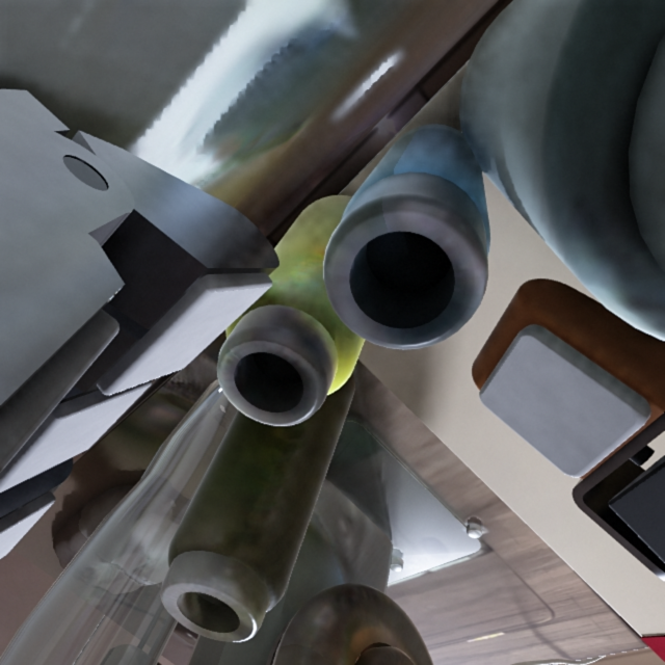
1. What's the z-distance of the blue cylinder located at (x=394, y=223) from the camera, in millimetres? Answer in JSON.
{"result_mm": 85}
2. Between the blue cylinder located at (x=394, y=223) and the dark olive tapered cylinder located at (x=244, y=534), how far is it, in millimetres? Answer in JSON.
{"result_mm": 155}
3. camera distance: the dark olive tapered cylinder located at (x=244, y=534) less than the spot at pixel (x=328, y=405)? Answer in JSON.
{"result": true}
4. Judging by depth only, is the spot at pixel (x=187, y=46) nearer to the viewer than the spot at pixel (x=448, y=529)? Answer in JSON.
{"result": true}
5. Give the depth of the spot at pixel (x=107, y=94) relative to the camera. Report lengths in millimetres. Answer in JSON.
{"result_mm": 69}
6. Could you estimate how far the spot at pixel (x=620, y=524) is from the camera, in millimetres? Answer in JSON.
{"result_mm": 87}
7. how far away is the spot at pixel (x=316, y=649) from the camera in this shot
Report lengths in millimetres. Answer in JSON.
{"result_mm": 237}
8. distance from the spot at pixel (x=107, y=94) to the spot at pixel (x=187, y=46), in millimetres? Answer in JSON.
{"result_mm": 17}
